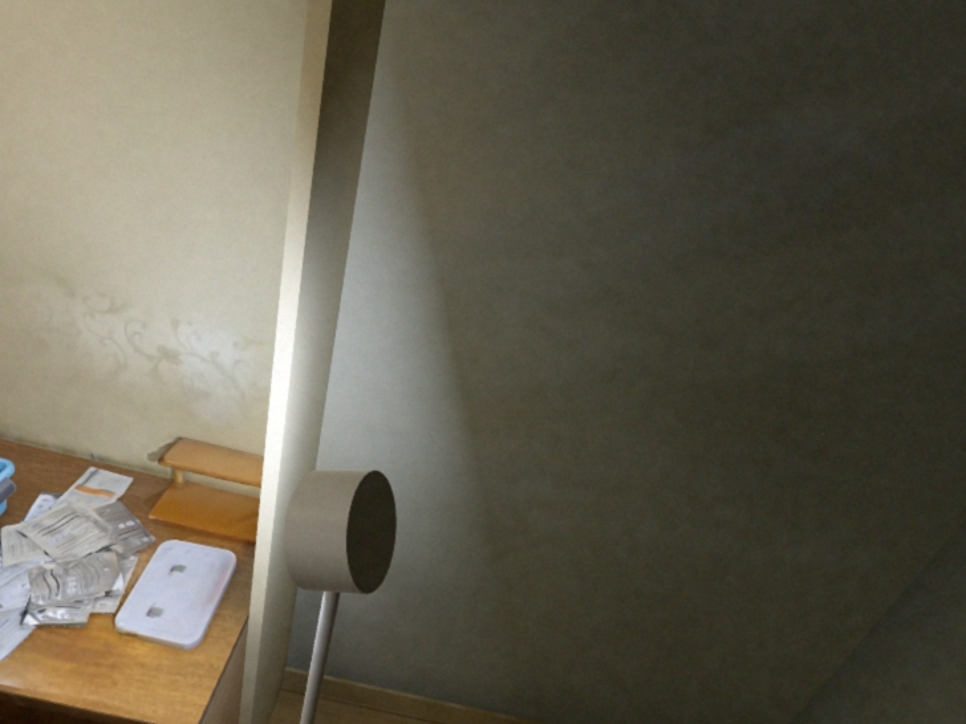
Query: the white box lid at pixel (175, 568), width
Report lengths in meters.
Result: The real width of the white box lid at pixel (175, 568) is about 0.19 m.
